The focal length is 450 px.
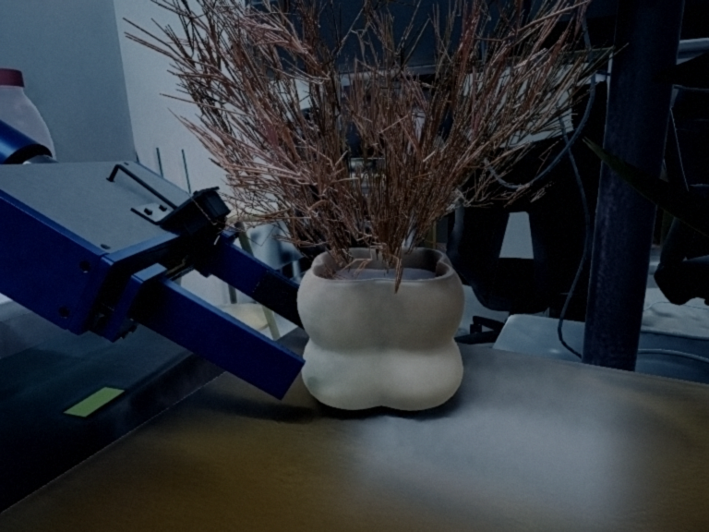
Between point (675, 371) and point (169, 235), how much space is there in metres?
0.596

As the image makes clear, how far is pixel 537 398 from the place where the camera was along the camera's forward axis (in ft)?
0.893

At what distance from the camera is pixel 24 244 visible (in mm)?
205

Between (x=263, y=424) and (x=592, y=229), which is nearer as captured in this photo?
(x=263, y=424)

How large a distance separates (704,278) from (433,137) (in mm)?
1717

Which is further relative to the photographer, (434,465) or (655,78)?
(434,465)

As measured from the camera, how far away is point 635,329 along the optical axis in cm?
44.0

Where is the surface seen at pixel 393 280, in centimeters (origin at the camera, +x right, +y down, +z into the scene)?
(2.1, 0.8, 23.6)

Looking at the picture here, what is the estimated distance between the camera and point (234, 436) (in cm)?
24.4

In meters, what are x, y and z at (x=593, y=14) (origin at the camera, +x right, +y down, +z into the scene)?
(0.244, -0.257, 0.458)

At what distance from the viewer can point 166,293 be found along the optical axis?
0.759 ft

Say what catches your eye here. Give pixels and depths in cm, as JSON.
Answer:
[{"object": "cable", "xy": [585, 118], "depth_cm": 42.7}]

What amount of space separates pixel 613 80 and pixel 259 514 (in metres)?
0.444

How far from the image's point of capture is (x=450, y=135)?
0.241 meters

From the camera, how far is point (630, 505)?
190mm

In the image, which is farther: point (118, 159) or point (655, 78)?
point (118, 159)

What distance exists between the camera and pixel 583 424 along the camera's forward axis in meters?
0.246

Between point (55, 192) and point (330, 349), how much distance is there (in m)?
0.166
